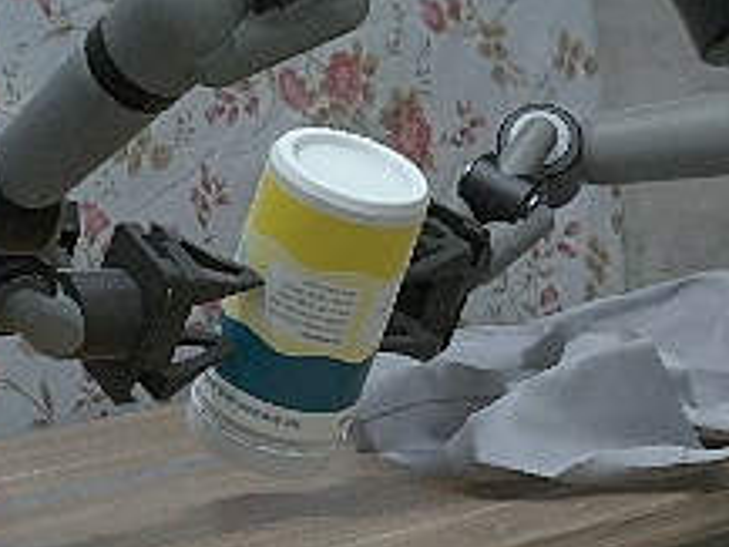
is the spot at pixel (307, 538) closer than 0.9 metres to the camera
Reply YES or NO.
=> NO
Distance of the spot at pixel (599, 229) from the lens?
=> 3.26 metres
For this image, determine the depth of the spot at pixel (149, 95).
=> 1.87 metres
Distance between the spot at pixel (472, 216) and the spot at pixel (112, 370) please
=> 0.37 metres
